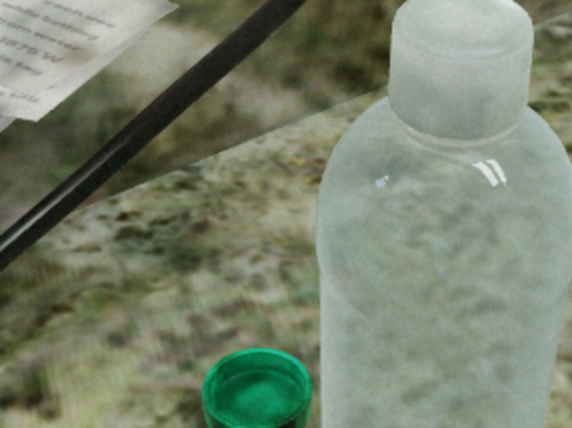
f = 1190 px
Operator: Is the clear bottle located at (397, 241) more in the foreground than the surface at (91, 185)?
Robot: yes
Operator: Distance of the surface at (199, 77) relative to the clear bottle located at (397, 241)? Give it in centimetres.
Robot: about 13.5cm
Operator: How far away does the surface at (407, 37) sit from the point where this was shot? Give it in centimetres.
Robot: about 22.9cm
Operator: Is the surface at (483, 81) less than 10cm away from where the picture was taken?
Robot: no
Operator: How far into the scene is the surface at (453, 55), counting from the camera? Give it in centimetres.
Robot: about 22.4cm
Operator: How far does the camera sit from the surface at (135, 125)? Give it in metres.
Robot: about 0.359m
